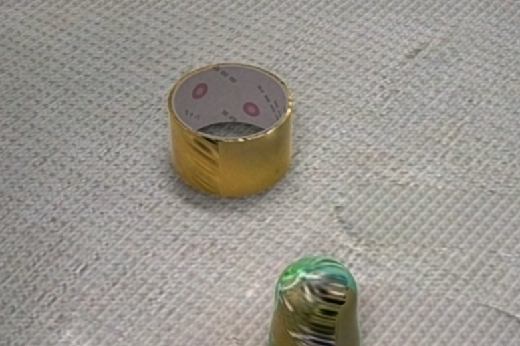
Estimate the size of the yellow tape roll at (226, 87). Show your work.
True span: about 10.0 cm
Edge pixels: (229, 62), (229, 196)
Span in the image = 196 - 62 = 134 px
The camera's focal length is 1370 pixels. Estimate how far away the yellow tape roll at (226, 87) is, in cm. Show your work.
Distance from the camera = focal length * true span / span in the image = 1370 * 10.0 / 134 = 102.2 cm
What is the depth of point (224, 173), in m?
0.946
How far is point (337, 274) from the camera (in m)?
0.828
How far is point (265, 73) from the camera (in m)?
0.975
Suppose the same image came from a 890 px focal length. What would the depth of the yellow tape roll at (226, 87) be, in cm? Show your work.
Distance from the camera = focal length * true span / span in the image = 890 * 10.0 / 134 = 66.4 cm
